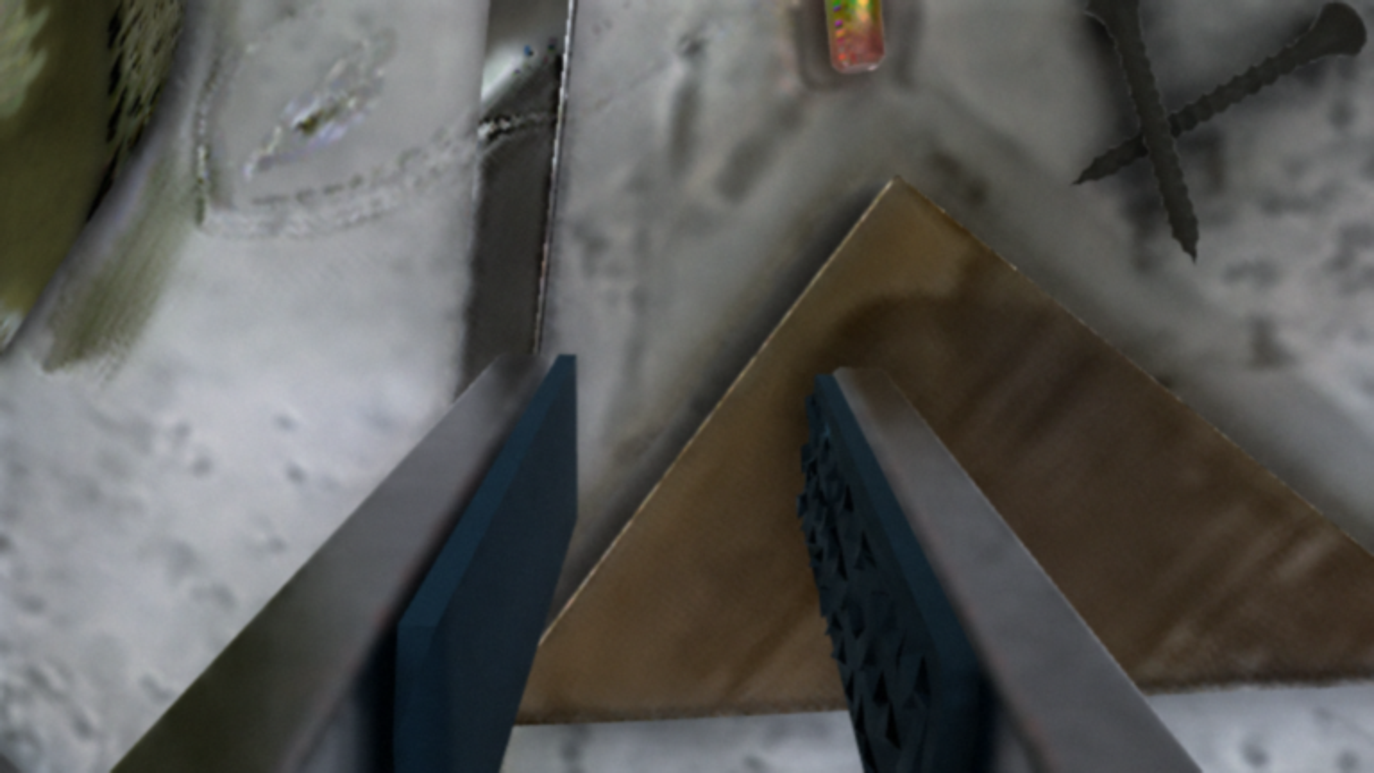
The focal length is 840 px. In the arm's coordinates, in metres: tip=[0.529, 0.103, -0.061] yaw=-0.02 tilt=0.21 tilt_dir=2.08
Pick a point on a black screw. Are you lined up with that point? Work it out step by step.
Black screw: pixel (1138, 68)
Spot straight below the gripper: (714, 399)
Offset right in the picture ≈ 0.055 m
Offset up in the picture ≈ 0.049 m
Picture right, in the arm's axes = (cos(yaw), sin(yaw)) = (cos(-0.02), sin(-0.02)) = (1.000, -0.020)
Picture up, in the arm's axes = (-sin(yaw), cos(yaw)) = (0.020, 1.000)
Move = offset right × picture right + offset up × picture up = 0.055 × (1.000, -0.020) + 0.049 × (0.020, 1.000) = (0.056, 0.048) m
Goal = tip + move = (0.529, 0.103) + (0.056, 0.048) = (0.585, 0.151) m
Length of the move = √(0.056² + 0.048²) = 0.074 m
Lined up (within 0.02 m)? 0.074 ≥ 0.02, so no
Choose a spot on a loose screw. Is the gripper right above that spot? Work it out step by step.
Loose screw: pixel (1337, 36)
Spot straight below the gripper: (714, 399)
Offset right in the picture ≈ 0.079 m
Offset up in the picture ≈ 0.054 m
Picture right, in the arm's axes = (cos(yaw), sin(yaw)) = (cos(-0.02), sin(-0.02)) = (1.000, -0.020)
Picture up, in the arm's axes = (-sin(yaw), cos(yaw)) = (0.020, 1.000)
Move = offset right × picture right + offset up × picture up = 0.079 × (1.000, -0.020) + 0.054 × (0.020, 1.000) = (0.080, 0.052) m
Goal = tip + move = (0.529, 0.103) + (0.080, 0.052) = (0.609, 0.155) m
Length of the move = √(0.080² + 0.052²) = 0.095 m
Lined up (within 0.02 m)? 0.095 ≥ 0.02, so no
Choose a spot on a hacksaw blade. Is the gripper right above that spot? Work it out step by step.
Hacksaw blade: pixel (503, 288)
Spot straight below the gripper: (714, 399)
Offset right in the picture ≈ -0.033 m
Offset up in the picture ≈ 0.016 m
Picture right, in the arm's axes = (cos(yaw), sin(yaw)) = (cos(-0.02), sin(-0.02)) = (1.000, -0.020)
Picture up, in the arm's axes = (-sin(yaw), cos(yaw)) = (0.020, 1.000)
Move = offset right × picture right + offset up × picture up = -0.033 × (1.000, -0.020) + 0.016 × (0.020, 1.000) = (-0.033, 0.017) m
Goal = tip + move = (0.529, 0.103) + (-0.033, 0.017) = (0.496, 0.120) m
Length of the move = √((-0.033)² + 0.017²) = 0.037 m
Lined up (within 0.02 m)? 0.037 ≥ 0.02, so no
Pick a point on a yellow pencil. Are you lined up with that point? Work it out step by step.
Yellow pencil: pixel (847, 22)
Spot straight below the gripper: (714, 399)
Offset right in the picture ≈ 0.016 m
Offset up in the picture ≈ 0.054 m
Picture right, in the arm's axes = (cos(yaw), sin(yaw)) = (cos(-0.02), sin(-0.02)) = (1.000, -0.020)
Picture up, in the arm's axes = (-sin(yaw), cos(yaw)) = (0.020, 1.000)
Move = offset right × picture right + offset up × picture up = 0.016 × (1.000, -0.020) + 0.054 × (0.020, 1.000) = (0.017, 0.054) m
Goal = tip + move = (0.529, 0.103) + (0.017, 0.054) = (0.546, 0.157) m
Length of the move = √(0.017² + 0.054²) = 0.057 m
Lined up (within 0.02 m)? 0.057 ≥ 0.02, so no
